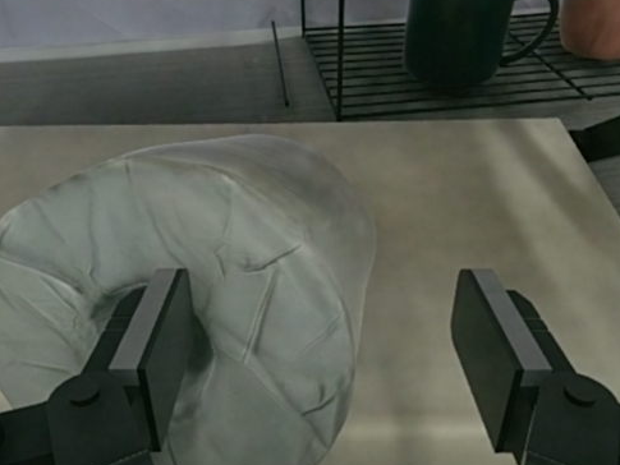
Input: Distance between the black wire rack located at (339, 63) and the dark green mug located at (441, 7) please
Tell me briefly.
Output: They're about 0.100m apart.
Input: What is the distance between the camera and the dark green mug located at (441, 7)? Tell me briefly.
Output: Somewhere near 0.417m.
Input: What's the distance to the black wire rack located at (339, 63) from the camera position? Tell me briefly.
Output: 0.390m or so.
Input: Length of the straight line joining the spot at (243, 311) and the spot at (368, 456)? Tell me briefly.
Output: Just about 0.125m.
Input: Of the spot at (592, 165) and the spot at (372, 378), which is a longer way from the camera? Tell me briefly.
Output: The spot at (592, 165) is deeper.
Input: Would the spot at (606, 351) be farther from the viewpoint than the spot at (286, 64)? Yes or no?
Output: no
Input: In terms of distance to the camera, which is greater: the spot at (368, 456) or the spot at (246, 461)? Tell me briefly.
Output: I'd go with the spot at (368, 456).
